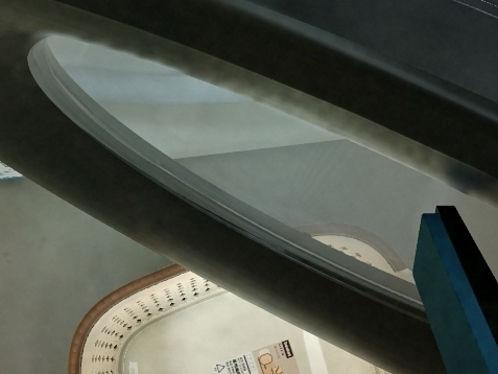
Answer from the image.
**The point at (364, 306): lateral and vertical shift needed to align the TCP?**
Right by 10.1 centimeters, down by 23.2 centimeters.

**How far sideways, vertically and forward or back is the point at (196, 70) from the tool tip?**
Right by 0.2 centimeters, up by 3.4 centimeters, forward by 0.8 centimeters.

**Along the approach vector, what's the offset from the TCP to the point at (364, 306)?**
Roughly 23.3 centimeters.

